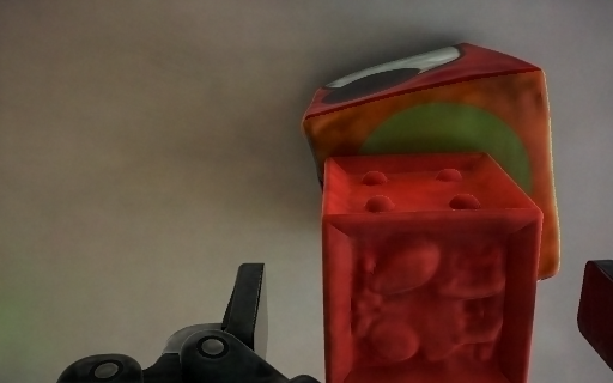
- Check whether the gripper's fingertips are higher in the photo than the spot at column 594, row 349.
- yes
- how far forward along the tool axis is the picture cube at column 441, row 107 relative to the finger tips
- around 3.3 centimeters
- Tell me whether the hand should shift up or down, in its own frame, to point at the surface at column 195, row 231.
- down
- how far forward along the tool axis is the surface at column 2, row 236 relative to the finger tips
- around 11.6 centimeters
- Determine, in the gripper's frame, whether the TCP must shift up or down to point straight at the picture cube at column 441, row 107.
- up
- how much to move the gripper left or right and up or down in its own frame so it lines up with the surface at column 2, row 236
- 18.4 centimeters to the left; 3.8 centimeters down
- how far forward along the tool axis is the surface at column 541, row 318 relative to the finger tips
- around 11.1 centimeters
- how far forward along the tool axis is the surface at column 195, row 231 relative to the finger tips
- around 11.4 centimeters
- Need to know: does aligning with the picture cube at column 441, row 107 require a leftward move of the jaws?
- no
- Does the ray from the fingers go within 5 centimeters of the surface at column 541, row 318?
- no
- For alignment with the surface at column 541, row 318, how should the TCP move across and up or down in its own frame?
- 9.3 centimeters to the right; 8.4 centimeters down
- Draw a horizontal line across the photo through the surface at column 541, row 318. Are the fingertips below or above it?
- above
